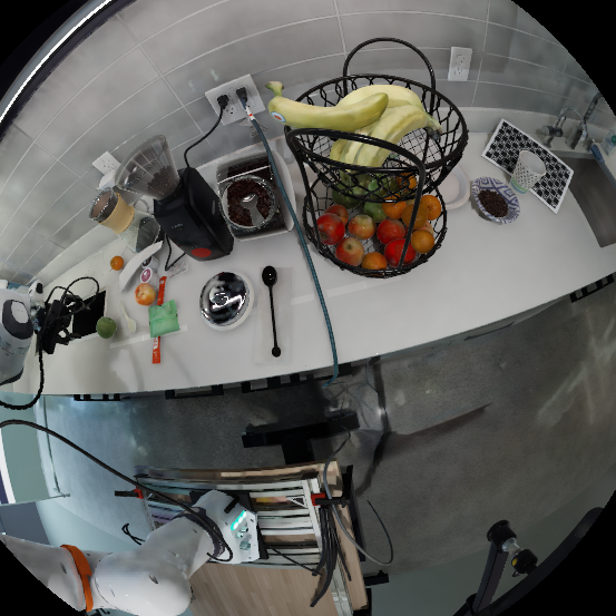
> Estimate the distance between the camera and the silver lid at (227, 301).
22.6 inches
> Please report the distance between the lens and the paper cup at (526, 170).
17.2 inches
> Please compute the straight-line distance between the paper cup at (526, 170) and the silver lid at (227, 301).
33.3 inches
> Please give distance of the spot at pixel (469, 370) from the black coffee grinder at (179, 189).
59.3 inches
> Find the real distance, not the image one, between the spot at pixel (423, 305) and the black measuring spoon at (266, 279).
14.3 inches
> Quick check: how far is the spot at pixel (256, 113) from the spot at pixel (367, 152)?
17.1 inches
